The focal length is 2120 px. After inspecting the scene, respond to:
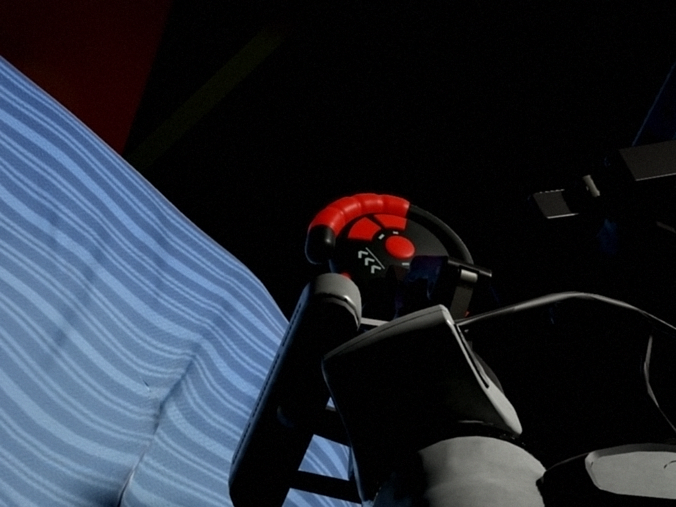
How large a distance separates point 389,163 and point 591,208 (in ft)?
3.520

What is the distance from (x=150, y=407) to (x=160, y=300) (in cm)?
15.0

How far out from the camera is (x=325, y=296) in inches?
38.60

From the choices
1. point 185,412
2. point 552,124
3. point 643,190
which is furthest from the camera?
point 552,124

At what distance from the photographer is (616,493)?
88.5cm

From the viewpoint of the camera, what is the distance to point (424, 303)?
112.0cm

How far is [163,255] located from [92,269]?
0.389ft

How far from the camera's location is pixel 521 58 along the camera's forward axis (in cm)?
221.0

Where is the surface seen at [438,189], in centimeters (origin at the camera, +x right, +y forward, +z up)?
(10.9, 229.4, 7.0)

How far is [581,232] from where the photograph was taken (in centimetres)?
230.9

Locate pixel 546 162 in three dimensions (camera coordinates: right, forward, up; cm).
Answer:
(22.3, 226.9, 9.7)

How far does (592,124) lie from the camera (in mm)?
2243

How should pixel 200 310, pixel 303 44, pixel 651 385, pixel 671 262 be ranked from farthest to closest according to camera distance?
pixel 303 44
pixel 651 385
pixel 200 310
pixel 671 262

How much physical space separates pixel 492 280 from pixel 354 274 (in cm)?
13.0

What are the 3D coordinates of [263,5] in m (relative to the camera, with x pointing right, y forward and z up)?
(-0.098, 2.763, 0.323)

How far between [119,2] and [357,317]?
7.179ft

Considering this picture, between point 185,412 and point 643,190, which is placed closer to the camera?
point 643,190

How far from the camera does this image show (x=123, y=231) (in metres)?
1.749

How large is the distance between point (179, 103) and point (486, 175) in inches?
23.99

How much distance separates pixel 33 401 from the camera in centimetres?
150.7

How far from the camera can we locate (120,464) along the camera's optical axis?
150.7 centimetres

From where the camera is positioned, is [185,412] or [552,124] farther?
[552,124]
